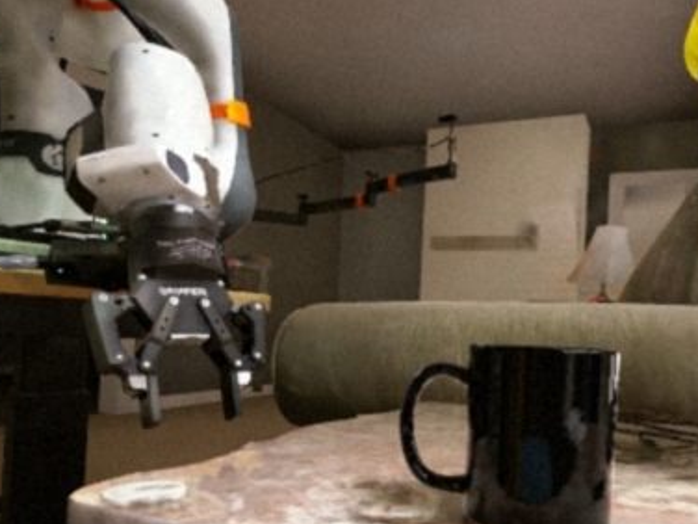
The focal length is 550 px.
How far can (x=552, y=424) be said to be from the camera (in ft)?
0.814

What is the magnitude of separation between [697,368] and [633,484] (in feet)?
1.172

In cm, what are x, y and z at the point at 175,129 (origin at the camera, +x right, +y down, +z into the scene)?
(-14.4, -11.1, 52.6)

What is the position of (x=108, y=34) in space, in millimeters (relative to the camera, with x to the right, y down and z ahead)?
(-343, -329, 939)

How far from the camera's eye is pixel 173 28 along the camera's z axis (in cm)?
64.8

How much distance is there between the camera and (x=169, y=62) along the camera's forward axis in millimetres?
553

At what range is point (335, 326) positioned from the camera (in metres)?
0.917

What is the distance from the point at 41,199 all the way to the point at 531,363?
80.2cm

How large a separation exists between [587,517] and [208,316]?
1.130 ft

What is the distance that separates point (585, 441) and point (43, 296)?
2.561ft

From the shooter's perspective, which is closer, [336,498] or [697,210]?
[336,498]

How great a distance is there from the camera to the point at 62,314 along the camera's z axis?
835 millimetres

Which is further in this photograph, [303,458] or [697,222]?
[697,222]

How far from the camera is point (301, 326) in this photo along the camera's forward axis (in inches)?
37.35

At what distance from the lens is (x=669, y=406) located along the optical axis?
621 mm

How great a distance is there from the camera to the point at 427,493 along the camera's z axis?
1.082ft

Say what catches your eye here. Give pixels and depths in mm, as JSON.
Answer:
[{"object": "electrical cord", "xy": [648, 446], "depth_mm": 448}, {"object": "black mug", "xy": [546, 435], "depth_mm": 248}]

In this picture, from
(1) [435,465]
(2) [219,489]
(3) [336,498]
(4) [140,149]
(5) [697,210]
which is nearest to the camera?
(3) [336,498]
